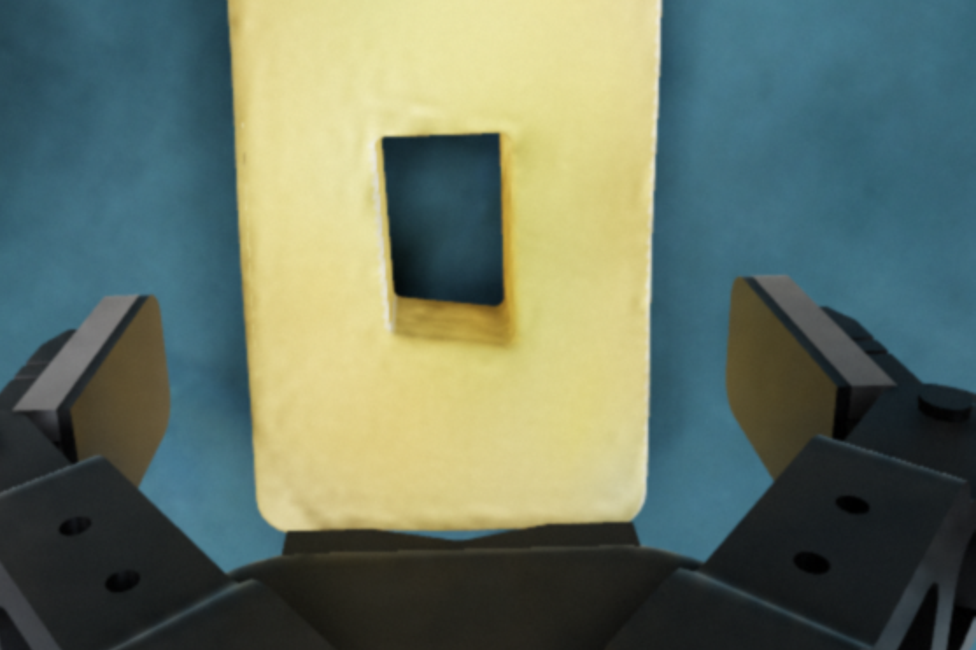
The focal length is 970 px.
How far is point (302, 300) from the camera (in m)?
0.17
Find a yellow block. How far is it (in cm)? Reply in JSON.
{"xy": [509, 58], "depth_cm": 16.1}
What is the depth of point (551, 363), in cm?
17.2
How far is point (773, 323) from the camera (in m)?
0.13
